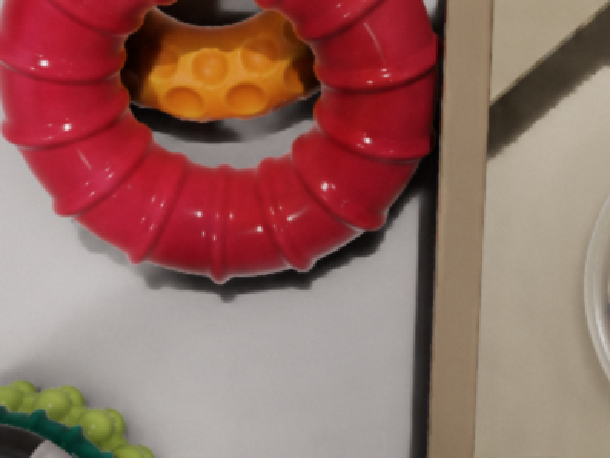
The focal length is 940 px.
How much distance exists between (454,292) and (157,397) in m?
0.10

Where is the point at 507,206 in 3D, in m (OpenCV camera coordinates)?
(0.049, -0.005, 0.224)

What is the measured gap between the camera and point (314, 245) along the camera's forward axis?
0.21 meters

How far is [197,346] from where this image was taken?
239mm

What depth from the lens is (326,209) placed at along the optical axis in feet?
0.67

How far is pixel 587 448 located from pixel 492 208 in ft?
0.20

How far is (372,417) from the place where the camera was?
0.23 metres

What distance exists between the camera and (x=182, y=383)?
24.0 cm

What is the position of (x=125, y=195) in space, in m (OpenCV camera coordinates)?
(-0.038, -0.007, 0.205)

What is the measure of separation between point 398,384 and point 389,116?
75 millimetres

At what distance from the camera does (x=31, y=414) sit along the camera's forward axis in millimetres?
224

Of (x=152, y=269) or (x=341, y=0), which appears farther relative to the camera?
(x=152, y=269)

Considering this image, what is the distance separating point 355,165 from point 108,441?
9.4 centimetres

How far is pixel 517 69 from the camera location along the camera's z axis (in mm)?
173

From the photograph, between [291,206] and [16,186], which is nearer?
[291,206]

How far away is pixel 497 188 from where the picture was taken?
0.734ft

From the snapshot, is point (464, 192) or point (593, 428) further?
point (593, 428)

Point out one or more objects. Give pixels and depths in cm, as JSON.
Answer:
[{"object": "red ring", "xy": [99, 162], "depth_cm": 20.2}]
